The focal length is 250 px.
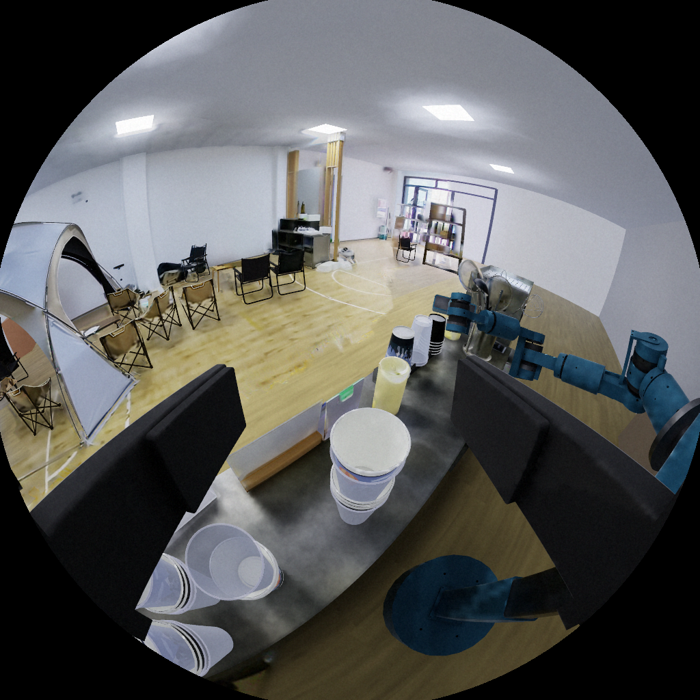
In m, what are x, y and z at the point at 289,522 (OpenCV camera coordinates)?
(-0.114, 0.327, 0.380)

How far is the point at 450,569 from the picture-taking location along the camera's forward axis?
30.86 inches

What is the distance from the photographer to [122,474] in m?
0.026

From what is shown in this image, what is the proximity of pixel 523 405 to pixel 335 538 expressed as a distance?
0.467m

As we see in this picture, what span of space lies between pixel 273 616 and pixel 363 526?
0.803 ft

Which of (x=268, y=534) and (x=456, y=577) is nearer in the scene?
(x=268, y=534)

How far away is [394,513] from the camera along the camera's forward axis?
40.8cm

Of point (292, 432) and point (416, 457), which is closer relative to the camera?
point (292, 432)

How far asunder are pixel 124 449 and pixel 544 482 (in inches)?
3.08

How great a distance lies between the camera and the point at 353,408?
0.566 metres

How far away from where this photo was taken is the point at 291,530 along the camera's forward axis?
367 millimetres

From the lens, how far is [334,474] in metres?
0.325

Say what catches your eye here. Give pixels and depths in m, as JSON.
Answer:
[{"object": "white sign", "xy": [285, 440], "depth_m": 0.448}, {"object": "pale yellow pillar candle", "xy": [387, 379], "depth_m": 0.549}]

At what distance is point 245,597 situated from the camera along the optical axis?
169mm

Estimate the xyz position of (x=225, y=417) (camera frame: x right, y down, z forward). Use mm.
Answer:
(-36, 20, 64)

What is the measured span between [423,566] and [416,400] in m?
0.896

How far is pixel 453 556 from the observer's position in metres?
0.840

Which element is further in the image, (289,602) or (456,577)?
(456,577)
